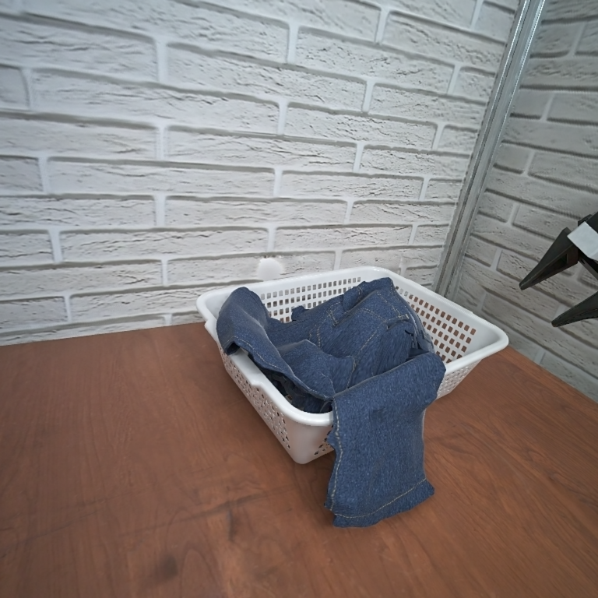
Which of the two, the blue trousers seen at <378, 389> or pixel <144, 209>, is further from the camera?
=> pixel <144, 209>
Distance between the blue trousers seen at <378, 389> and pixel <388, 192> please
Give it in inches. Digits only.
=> 18.3
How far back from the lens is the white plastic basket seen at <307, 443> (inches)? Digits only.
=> 14.9
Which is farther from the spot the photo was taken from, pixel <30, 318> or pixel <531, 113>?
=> pixel <531, 113>
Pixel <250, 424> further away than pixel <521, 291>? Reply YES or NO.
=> NO
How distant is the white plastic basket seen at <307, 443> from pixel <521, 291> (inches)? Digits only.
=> 22.2
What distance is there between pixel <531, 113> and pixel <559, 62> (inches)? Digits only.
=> 3.1
